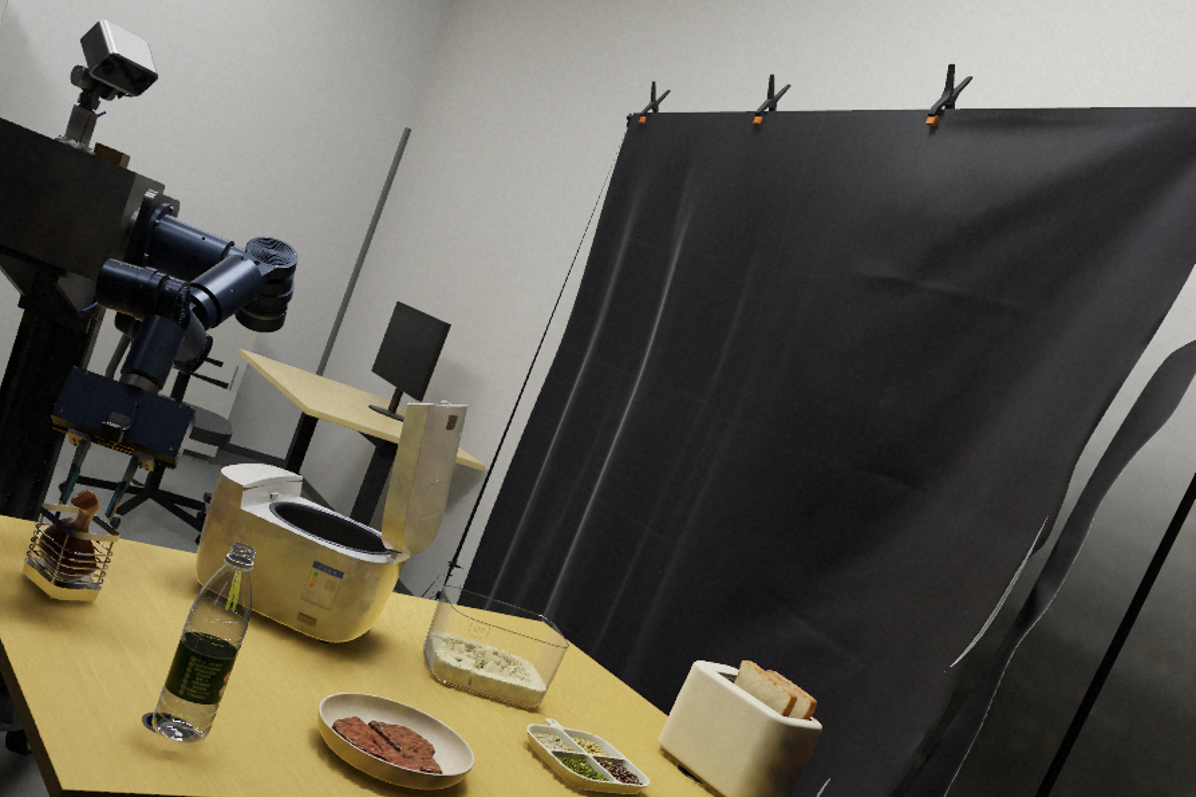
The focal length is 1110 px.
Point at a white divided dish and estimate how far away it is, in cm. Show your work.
Location: (616, 785)
Edge pixels: (527, 732), (641, 788)
Apparent span = √((641 - 527)² + (788 - 732)²) = 127 px
Real span ≈ 18.2 cm
Depth = focal length · real span / apparent span = 1110 · 18.2 / 127 = 159.1 cm
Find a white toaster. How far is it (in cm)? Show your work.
Location: (761, 748)
Edge pixels: (675, 700), (799, 779)
Apparent span = √((799 - 675)² + (779 - 700)²) = 147 px
Real span ≈ 23.2 cm
Depth = focal length · real span / apparent span = 1110 · 23.2 / 147 = 175.2 cm
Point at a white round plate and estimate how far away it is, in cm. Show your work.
Location: (461, 760)
Edge pixels: (317, 711), (468, 772)
Apparent span = √((468 - 317)² + (772 - 711)²) = 163 px
Real span ≈ 20.6 cm
Depth = focal length · real span / apparent span = 1110 · 20.6 / 163 = 140.3 cm
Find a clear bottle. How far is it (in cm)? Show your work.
Location: (197, 697)
Edge pixels: (175, 741), (244, 543)
Apparent span = √((244 - 175)² + (741 - 543)²) = 210 px
Real span ≈ 23.1 cm
Depth = focal length · real span / apparent span = 1110 · 23.1 / 210 = 122.1 cm
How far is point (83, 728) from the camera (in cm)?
117.1
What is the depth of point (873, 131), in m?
2.541
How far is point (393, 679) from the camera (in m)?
1.682
